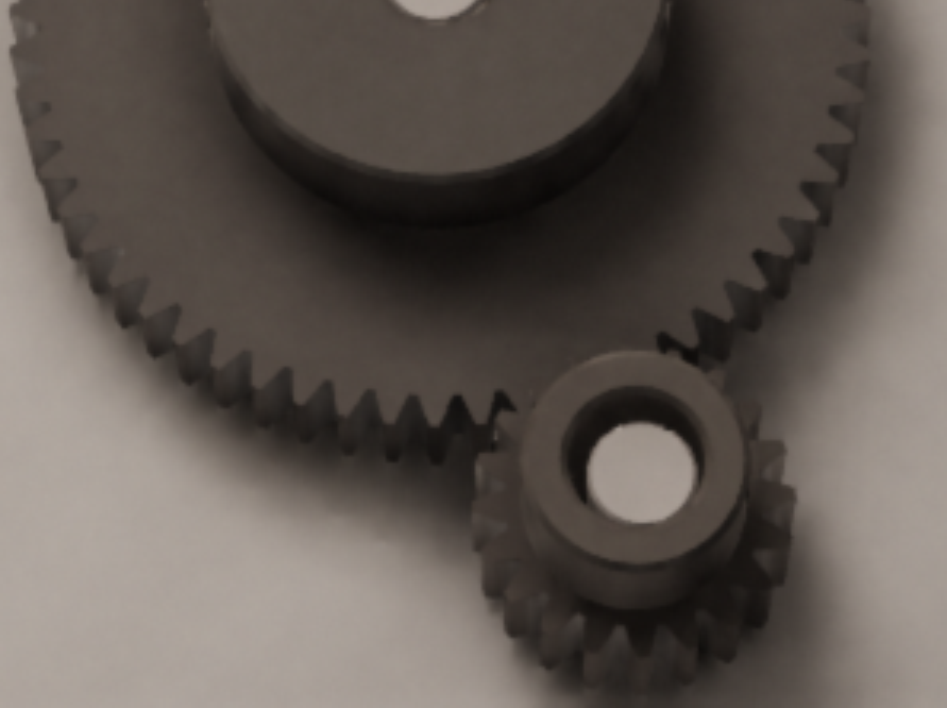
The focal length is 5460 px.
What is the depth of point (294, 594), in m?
0.39
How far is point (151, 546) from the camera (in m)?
0.39
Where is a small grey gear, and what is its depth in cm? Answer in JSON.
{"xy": [543, 575], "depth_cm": 38.1}
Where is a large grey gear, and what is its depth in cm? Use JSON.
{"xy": [495, 183], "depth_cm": 38.3}
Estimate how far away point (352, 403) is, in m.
0.39
